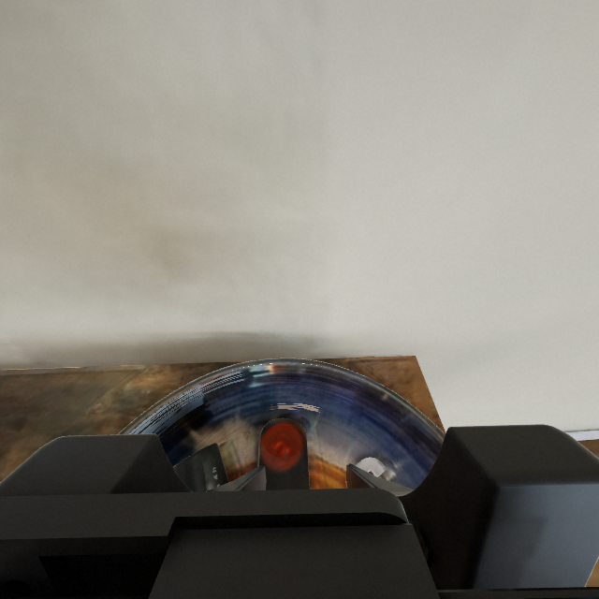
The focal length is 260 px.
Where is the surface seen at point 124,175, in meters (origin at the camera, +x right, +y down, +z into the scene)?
(-0.073, -0.052, 0.108)

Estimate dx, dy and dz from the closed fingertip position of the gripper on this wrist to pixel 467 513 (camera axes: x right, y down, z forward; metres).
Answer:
(0.024, -0.058, -0.097)

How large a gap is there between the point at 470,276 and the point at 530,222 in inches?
1.79

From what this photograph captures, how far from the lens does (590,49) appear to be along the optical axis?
0.09m

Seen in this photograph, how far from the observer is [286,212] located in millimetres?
128

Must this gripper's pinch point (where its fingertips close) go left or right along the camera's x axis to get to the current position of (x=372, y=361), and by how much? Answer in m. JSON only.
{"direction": "right", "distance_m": 0.073}

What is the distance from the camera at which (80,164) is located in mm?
103

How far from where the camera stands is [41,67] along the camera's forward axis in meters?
0.08

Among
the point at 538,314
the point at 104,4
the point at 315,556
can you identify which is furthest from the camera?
the point at 538,314

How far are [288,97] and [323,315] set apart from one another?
14.2 cm

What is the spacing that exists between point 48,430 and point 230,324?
0.17 m

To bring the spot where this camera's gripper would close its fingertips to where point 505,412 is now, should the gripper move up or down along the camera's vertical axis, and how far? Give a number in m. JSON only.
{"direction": "down", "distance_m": 0.154}

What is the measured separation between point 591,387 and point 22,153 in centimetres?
74.6

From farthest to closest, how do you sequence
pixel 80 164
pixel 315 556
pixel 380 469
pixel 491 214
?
pixel 380 469 → pixel 491 214 → pixel 80 164 → pixel 315 556

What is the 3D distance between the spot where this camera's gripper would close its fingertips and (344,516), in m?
0.12

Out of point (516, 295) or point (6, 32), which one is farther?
point (516, 295)

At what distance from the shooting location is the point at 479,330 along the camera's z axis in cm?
24.7

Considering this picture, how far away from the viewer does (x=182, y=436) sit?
0.618 ft

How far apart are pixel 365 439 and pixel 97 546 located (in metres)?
0.21

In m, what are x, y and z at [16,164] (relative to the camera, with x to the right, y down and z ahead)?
(-0.111, -0.053, 0.101)

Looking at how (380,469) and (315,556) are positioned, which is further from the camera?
(380,469)

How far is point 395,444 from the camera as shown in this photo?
0.20 meters

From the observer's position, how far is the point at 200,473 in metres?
0.15

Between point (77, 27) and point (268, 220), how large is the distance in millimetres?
84

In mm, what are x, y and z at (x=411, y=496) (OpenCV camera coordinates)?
(27, 47, 62)

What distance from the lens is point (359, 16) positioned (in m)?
0.08

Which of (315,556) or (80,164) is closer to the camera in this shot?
(315,556)
